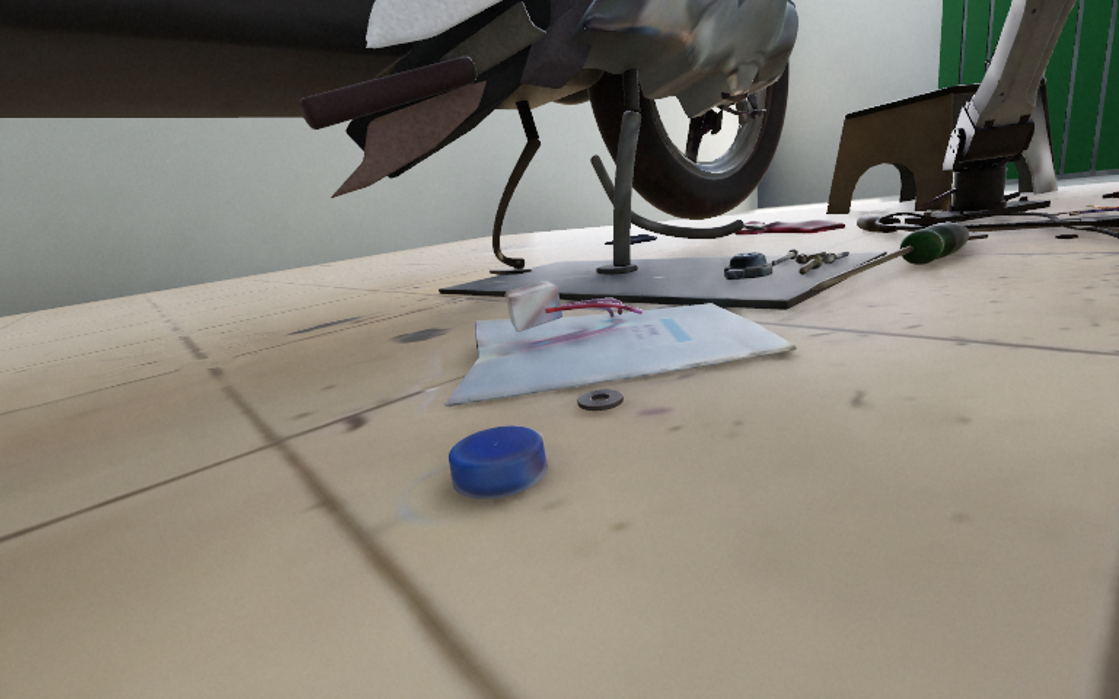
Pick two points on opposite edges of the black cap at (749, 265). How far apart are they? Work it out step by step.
True size ≈ 4.1 cm
Endpoints: (727, 265), (771, 265)
Size in the image = 771 - 727 = 44 px
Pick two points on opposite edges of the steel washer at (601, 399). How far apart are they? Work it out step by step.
True size ≈ 2.4 cm
Endpoints: (576, 399), (623, 399)
Size in the image = 623 - 576 = 47 px
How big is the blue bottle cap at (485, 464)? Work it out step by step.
True size ≈ 3.6 cm
Endpoints: (450, 472), (544, 453)
Size in the image = √((544 - 450)² + (472 - 453)²) = 96 px
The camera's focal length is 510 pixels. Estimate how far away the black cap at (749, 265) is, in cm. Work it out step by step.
Distance from the camera = focal length · true size / size in the image = 510 · 4.1 / 44 = 47.5 cm
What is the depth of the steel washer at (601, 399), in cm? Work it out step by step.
Distance from the camera = focal length · true size / size in the image = 510 · 2.4 / 47 = 26.0 cm
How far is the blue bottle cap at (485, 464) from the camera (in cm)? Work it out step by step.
Distance from the camera = focal length · true size / size in the image = 510 · 3.6 / 96 = 19.1 cm
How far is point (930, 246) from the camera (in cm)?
46.9
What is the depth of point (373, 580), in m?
0.152
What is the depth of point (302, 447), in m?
0.257
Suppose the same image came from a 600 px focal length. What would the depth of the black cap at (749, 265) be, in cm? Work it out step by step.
Distance from the camera = focal length · true size / size in the image = 600 · 4.1 / 44 = 55.9 cm
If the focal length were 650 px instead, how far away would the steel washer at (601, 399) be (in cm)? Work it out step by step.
Distance from the camera = focal length · true size / size in the image = 650 · 2.4 / 47 = 33.2 cm
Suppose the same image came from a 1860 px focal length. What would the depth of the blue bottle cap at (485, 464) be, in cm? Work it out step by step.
Distance from the camera = focal length · true size / size in the image = 1860 · 3.6 / 96 = 69.8 cm
